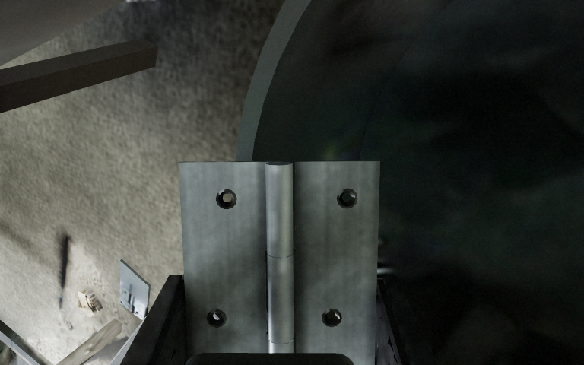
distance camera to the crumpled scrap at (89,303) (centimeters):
99.2
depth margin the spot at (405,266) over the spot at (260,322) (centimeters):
10.0
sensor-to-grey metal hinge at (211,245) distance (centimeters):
13.6
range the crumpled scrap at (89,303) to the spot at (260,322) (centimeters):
97.1
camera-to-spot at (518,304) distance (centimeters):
22.4
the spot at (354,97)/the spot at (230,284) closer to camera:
spot at (230,284)
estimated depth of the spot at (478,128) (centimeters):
20.5
